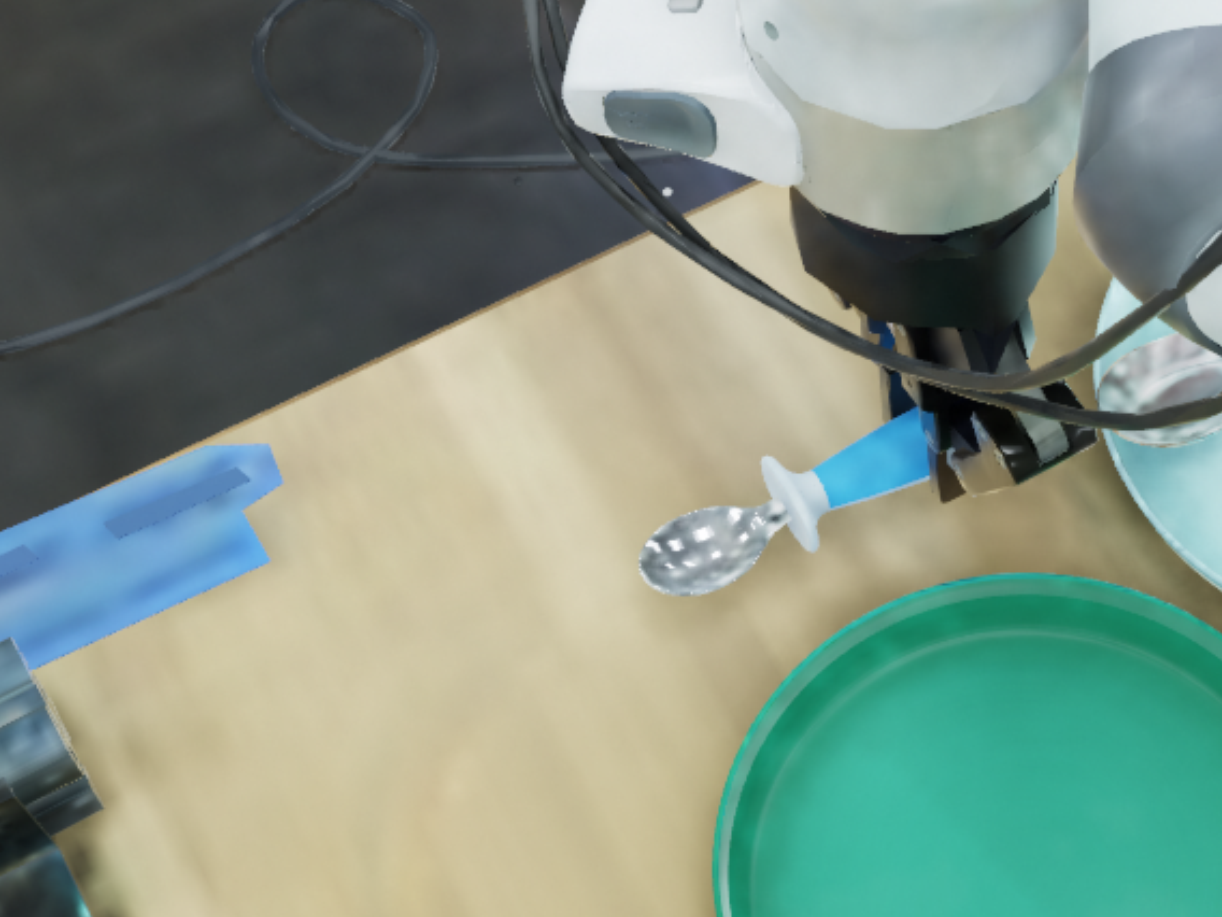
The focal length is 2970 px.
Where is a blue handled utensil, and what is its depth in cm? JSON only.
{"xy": [719, 556], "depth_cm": 89.5}
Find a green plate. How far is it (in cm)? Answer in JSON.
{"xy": [1035, 827], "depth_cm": 88.0}
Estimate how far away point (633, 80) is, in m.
0.73
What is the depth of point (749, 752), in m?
0.88
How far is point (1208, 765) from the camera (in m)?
0.89
